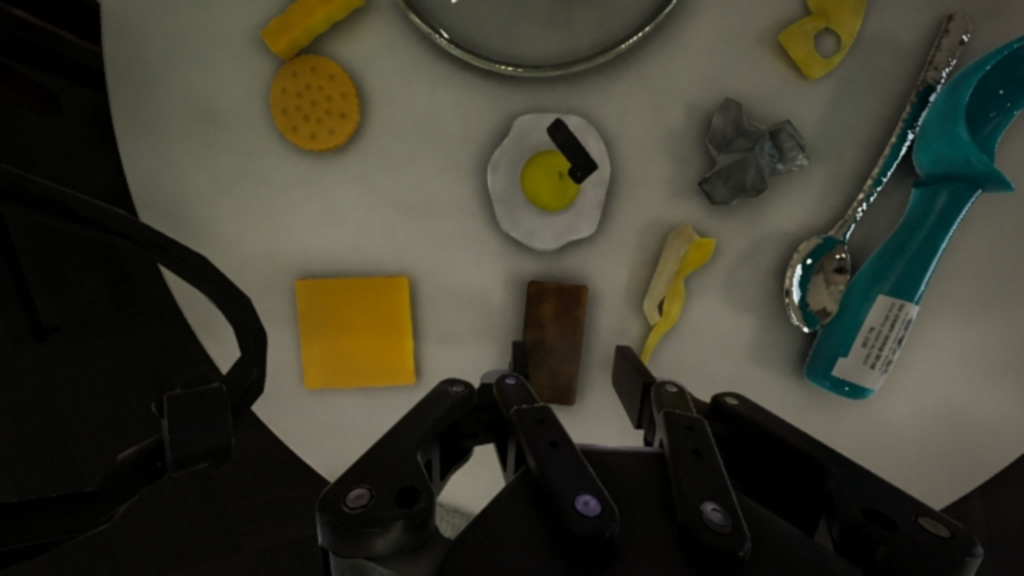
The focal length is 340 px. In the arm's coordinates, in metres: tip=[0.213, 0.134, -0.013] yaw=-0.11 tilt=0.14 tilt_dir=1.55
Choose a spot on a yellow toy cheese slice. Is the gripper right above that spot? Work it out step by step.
Yellow toy cheese slice: at (364, 327)
Where the gripper would land: (565, 350)
Error right in the image ≈ -0.113 m
Error up in the image ≈ 0.005 m
Image right, in the arm's axes = (cos(yaw), sin(yaw)) = (cos(-0.11), sin(-0.11)) = (0.994, -0.110)
Image up, in the arm's axes = (-sin(yaw), cos(yaw)) = (0.110, 0.994)
Move = error right × image right + error up × image up = -0.113 × (0.994, -0.110) + 0.005 × (0.110, 0.994) = (-0.112, 0.017) m
Goal = tip + move = (0.213, 0.134) + (-0.112, 0.017) = (0.101, 0.151) m
Length of the move = √((-0.112)² + 0.017²) = 0.113 m
Lined up (within 0.02 m)? 0.113 ≥ 0.02, so no
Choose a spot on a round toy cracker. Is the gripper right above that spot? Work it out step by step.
Round toy cracker: at (323, 100)
Where the gripper would land: (565, 350)
Error right in the image ≈ -0.134 m
Error up in the image ≈ 0.124 m
Image right, in the arm's axes = (cos(yaw), sin(yaw)) = (cos(-0.11), sin(-0.11)) = (0.994, -0.110)
Image up, in the arm's axes = (-sin(yaw), cos(yaw)) = (0.110, 0.994)
Move = error right × image right + error up × image up = -0.134 × (0.994, -0.110) + 0.124 × (0.110, 0.994) = (-0.120, 0.138) m
Goal = tip + move = (0.213, 0.134) + (-0.120, 0.138) = (0.093, 0.272) m
Length of the move = √((-0.120)² + 0.138²) = 0.183 m
Lined up (within 0.02 m)? 0.183 ≥ 0.02, so no
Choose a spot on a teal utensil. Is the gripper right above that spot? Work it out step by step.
Teal utensil: at (954, 128)
Where the gripper would land: (565, 350)
Error right in the image ≈ 0.162 m
Error up in the image ≈ 0.118 m
Image right, in the arm's axes = (cos(yaw), sin(yaw)) = (cos(-0.11), sin(-0.11)) = (0.994, -0.110)
Image up, in the arm's axes = (-sin(yaw), cos(yaw)) = (0.110, 0.994)
Move = error right × image right + error up × image up = 0.162 × (0.994, -0.110) + 0.118 × (0.110, 0.994) = (0.174, 0.099) m
Goal = tip + move = (0.213, 0.134) + (0.174, 0.099) = (0.387, 0.233) m
Length of the move = √(0.174² + 0.099²) = 0.200 m
Lined up (within 0.02 m)? 0.200 ≥ 0.02, so no
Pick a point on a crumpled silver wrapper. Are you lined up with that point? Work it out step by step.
Crumpled silver wrapper: at (746, 152)
Where the gripper would land: (565, 350)
Error right in the image ≈ 0.076 m
Error up in the image ≈ 0.105 m
Image right, in the arm's axes = (cos(yaw), sin(yaw)) = (cos(-0.11), sin(-0.11)) = (0.994, -0.110)
Image up, in the arm's axes = (-sin(yaw), cos(yaw)) = (0.110, 0.994)
Move = error right × image right + error up × image up = 0.076 × (0.994, -0.110) + 0.105 × (0.110, 0.994) = (0.087, 0.096) m
Goal = tip + move = (0.213, 0.134) + (0.087, 0.096) = (0.300, 0.230) m
Length of the move = √(0.087² + 0.096²) = 0.130 m
Lined up (within 0.02 m)? 0.130 ≥ 0.02, so no
